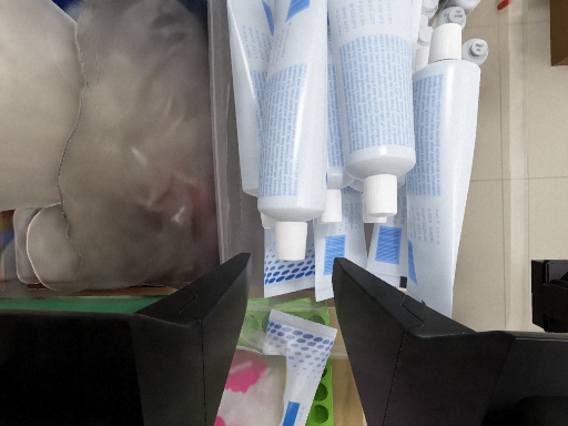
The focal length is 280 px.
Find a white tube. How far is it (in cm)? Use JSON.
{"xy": [295, 118], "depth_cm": 13.7}
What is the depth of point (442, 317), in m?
0.063
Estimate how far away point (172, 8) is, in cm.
20.9
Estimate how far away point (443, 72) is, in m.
0.151
